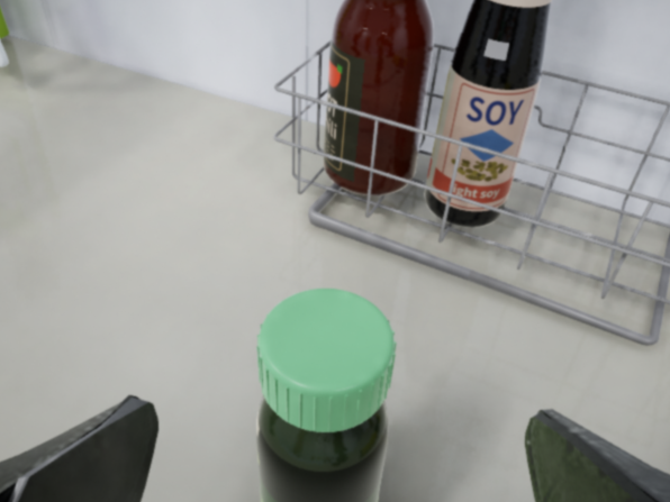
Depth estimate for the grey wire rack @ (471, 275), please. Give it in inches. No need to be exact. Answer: 14 in
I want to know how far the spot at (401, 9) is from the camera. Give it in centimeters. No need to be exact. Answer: 31 cm
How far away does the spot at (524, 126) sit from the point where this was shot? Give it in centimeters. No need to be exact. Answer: 32 cm
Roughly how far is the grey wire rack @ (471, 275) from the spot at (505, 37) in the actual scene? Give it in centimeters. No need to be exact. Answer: 13 cm
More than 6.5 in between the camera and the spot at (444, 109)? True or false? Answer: true
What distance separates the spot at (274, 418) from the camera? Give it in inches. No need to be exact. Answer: 7 in
